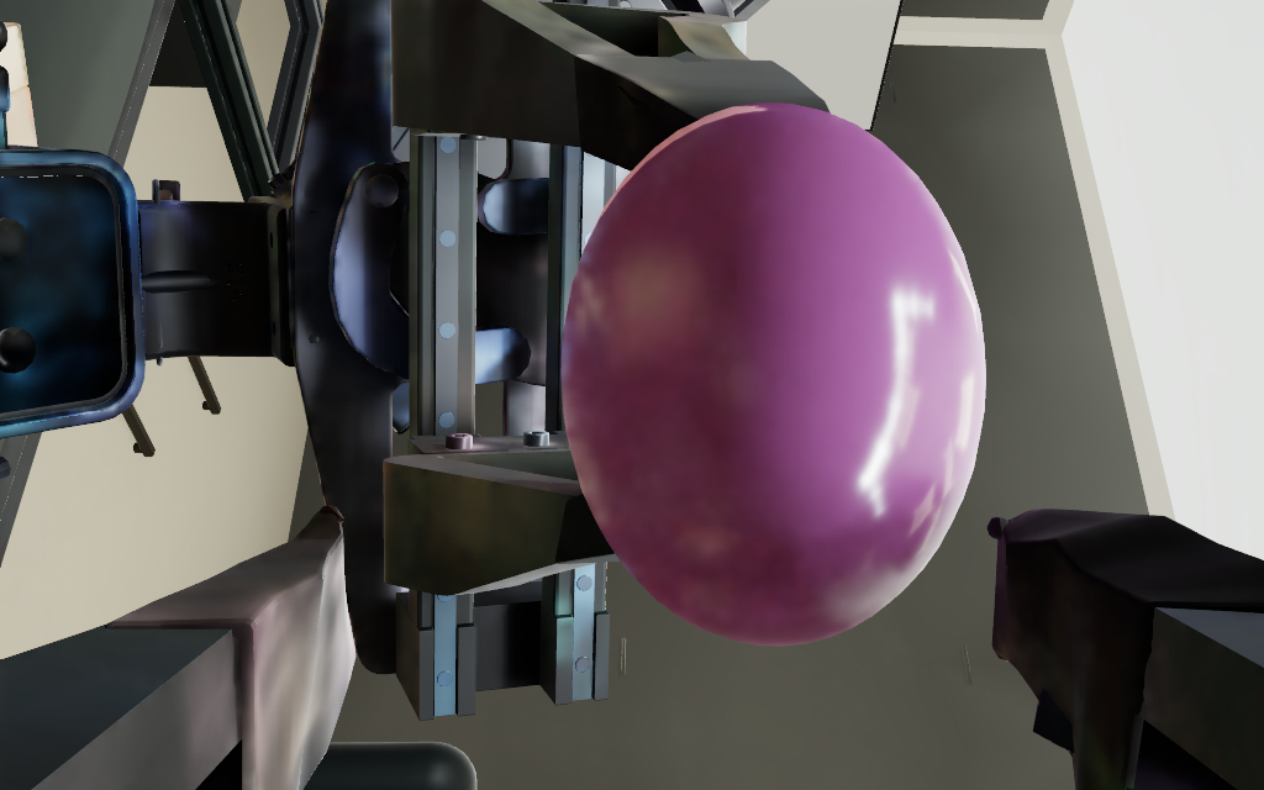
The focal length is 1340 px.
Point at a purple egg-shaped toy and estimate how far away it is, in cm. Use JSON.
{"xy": [784, 240], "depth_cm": 11.1}
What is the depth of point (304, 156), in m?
0.228
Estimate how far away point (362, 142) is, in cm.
23.1
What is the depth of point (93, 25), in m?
0.574
